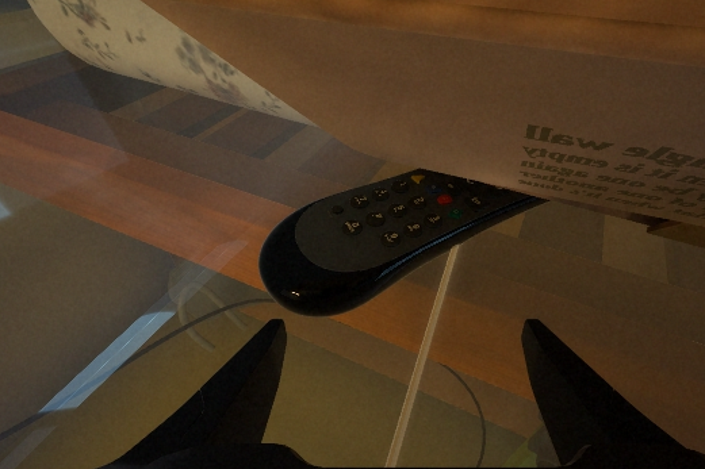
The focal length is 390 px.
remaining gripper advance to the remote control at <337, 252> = 3 centimeters
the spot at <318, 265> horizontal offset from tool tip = left 3 centimeters
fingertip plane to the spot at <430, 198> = 6 centimeters
